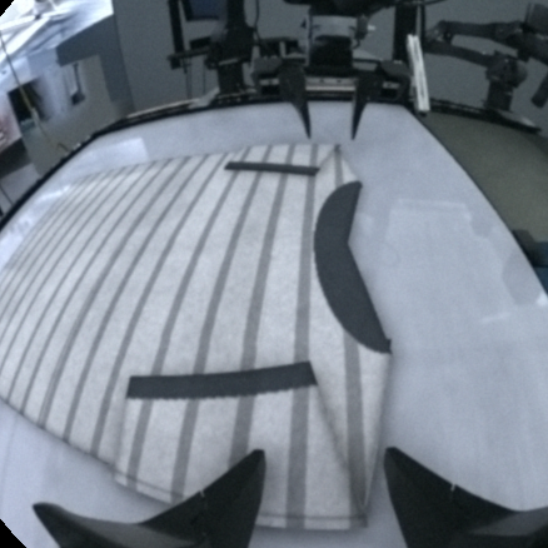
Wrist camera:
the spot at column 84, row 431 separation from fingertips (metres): 0.135
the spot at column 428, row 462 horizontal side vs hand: right
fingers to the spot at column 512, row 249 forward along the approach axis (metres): 0.110
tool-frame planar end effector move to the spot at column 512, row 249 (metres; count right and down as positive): [0.166, -0.087]
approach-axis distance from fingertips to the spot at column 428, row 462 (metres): 0.014
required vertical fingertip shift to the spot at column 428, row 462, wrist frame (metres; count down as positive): 0.019
